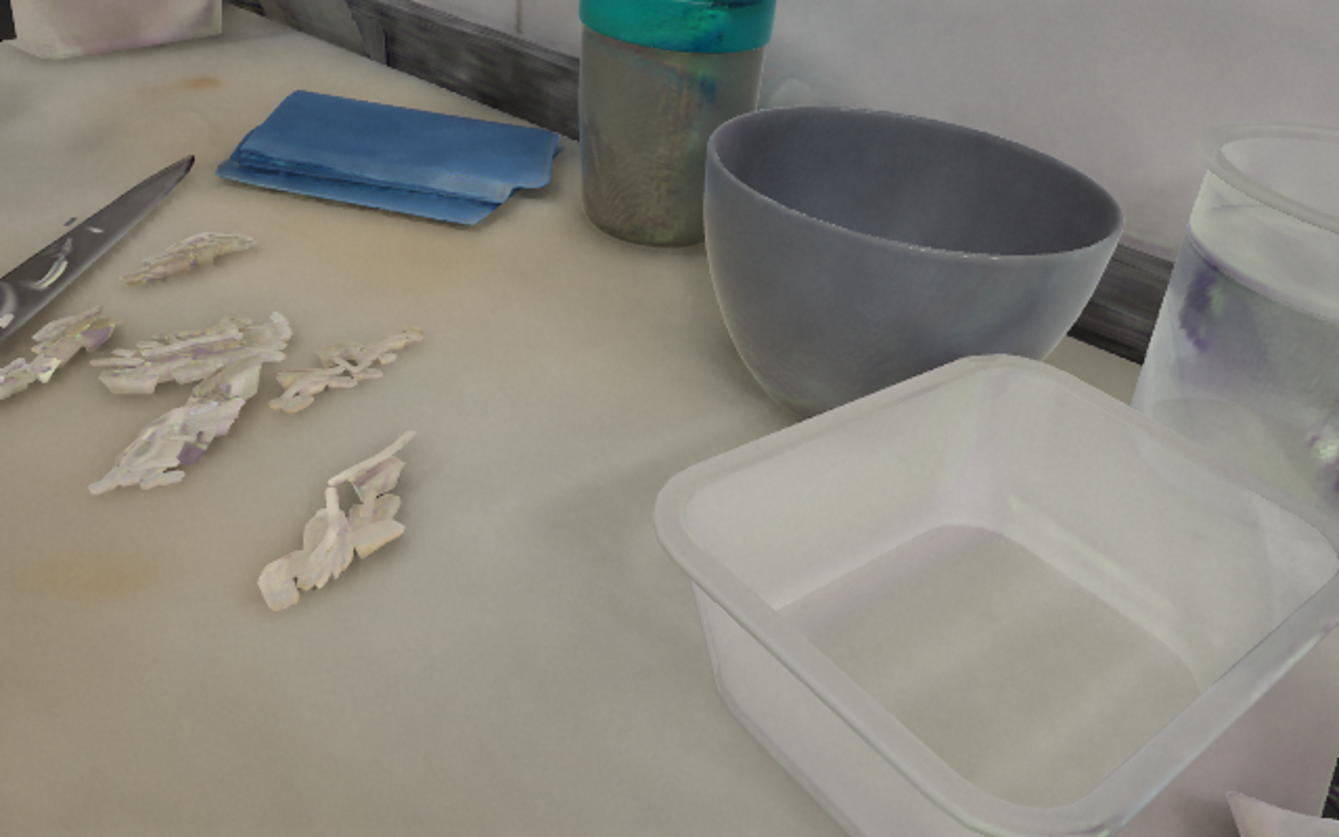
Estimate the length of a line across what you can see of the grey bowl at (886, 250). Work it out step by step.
Physical size ~ 14.6 cm
Edge pixels: (713, 282), (1100, 185)
Size in pixels = sqrt((1100 - 713)**2 + (282 - 185)**2) = 399 px
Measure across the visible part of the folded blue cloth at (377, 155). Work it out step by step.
Physical size ~ 14.9 cm
Edge pixels: (245, 134), (547, 183)
Size in pixels = sqrt((547 - 245)**2 + (183 - 134)**2) = 306 px
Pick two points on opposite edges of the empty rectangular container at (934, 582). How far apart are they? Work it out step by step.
Physical size ~ 16.0 cm
Edge pixels: (734, 717), (1292, 495)
Size in pixels = sqrt((1292 - 734)**2 + (717 - 495)**2) = 601 px
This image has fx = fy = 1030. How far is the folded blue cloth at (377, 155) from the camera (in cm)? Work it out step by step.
Depth = focal length * physical size / size in pixels = 1030 * 14.9 / 306 = 50.2 cm
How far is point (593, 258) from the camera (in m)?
0.468
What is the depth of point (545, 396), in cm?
37.0
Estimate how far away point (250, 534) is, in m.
0.294
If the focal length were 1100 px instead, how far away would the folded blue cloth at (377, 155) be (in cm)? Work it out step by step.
Depth = focal length * physical size / size in pixels = 1100 * 14.9 / 306 = 53.6 cm
